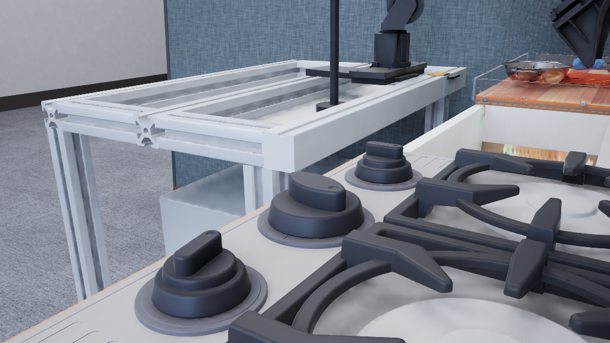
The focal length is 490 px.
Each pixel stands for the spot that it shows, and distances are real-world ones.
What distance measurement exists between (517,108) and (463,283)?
0.518 metres

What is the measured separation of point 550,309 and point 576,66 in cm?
72.1

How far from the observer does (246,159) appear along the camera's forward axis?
20.74 inches

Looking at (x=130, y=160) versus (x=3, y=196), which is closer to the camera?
(x=3, y=196)

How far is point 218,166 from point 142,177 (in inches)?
21.43

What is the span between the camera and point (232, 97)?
27.62 inches

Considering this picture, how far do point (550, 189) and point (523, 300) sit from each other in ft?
0.367

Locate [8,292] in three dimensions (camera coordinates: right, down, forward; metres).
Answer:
(-0.723, 0.296, 1.196)

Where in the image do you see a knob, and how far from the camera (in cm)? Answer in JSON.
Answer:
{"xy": [186, 273], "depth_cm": 16.9}

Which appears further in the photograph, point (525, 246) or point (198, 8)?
point (198, 8)

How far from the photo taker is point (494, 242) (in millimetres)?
201

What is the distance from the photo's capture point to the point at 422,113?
3.970 feet

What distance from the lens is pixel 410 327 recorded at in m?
0.154

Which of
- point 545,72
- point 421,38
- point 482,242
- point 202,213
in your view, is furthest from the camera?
point 421,38

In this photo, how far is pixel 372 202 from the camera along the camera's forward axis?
27.2 cm

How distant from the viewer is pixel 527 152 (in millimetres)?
649

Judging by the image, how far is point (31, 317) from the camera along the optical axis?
109.8 centimetres

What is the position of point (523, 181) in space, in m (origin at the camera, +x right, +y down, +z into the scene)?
(0.133, 0.006, 0.299)
